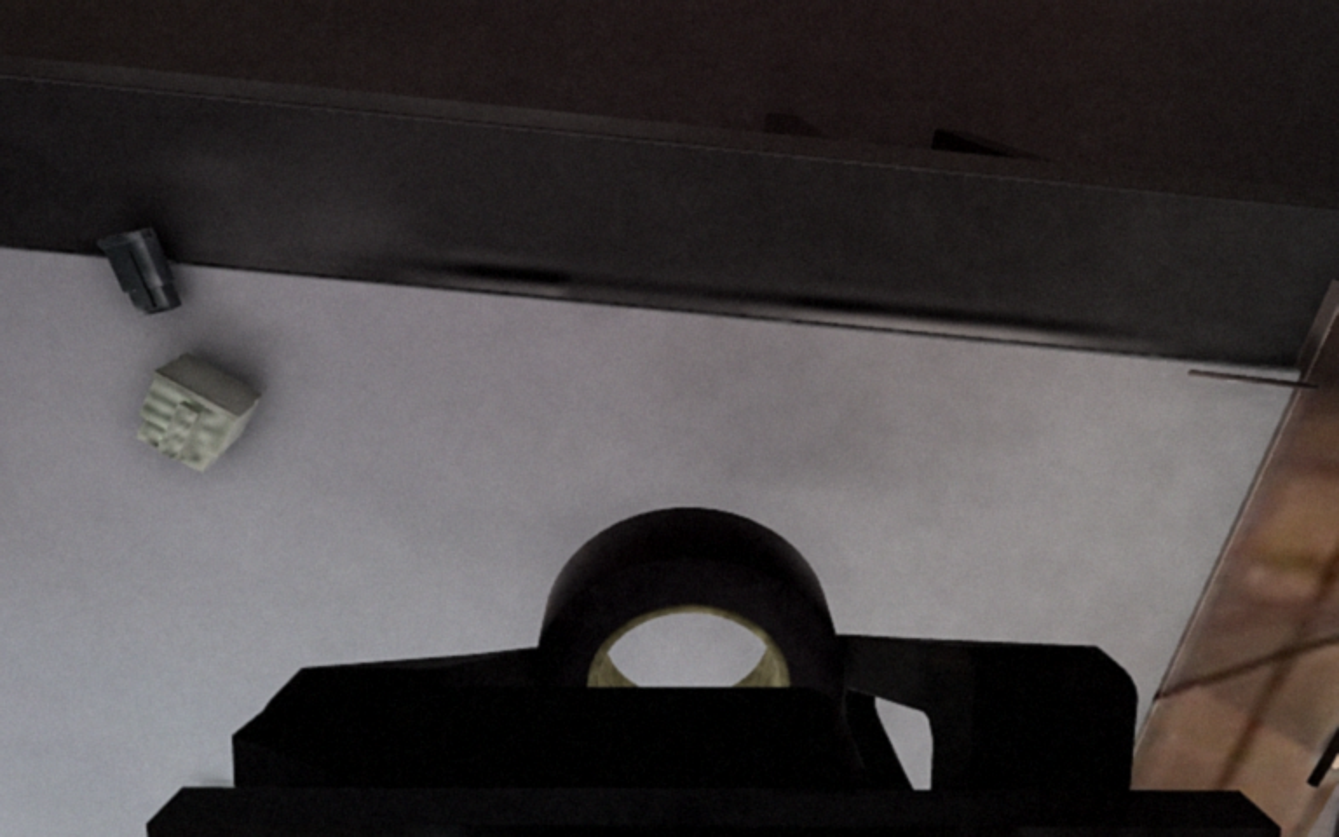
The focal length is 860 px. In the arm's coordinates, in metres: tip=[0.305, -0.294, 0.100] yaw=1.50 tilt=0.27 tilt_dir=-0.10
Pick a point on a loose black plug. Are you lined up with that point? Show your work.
Loose black plug: at (152, 279)
Spot straight below the gripper: (685, 546)
Error right in the picture ~ -0.120 m
Error up in the picture ~ 0.074 m
Picture right, in the arm's axes = (cos(yaw), sin(yaw)) = (cos(1.50), sin(1.50)) = (0.071, 0.997)
Picture up, in the arm's axes = (-sin(yaw), cos(yaw)) = (-0.997, 0.071)
Move = error right * picture right + error up * picture up = -0.120 * (0.071, 0.997) + 0.074 * (-0.997, 0.071) = (-0.082, -0.114) m
Target = tip + move = (0.305, -0.294) + (-0.082, -0.114) = (0.223, -0.408) m
Distance to move = sqrt((-0.082)**2 + (-0.114)**2) = 0.140 m
Lined up (within 0.02 m)? 0.140 >= 0.02, so no
